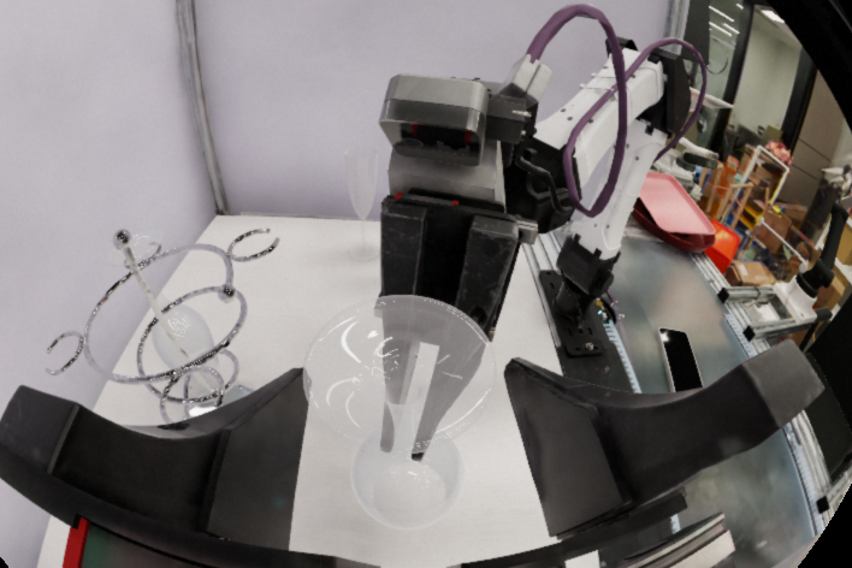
In the pointing direction, the distance still to close between the jaws and the wine glass rack at (120, 240) is 7.1 cm.
To grasp the wine glass rack at (120, 240), the jaws have to slide left.
The left/right displacement of the spot at (246, 366) relative to the tool tip is 21.8 cm left.
Right now, the spot at (396, 209) is 6.9 cm from the gripper tips.
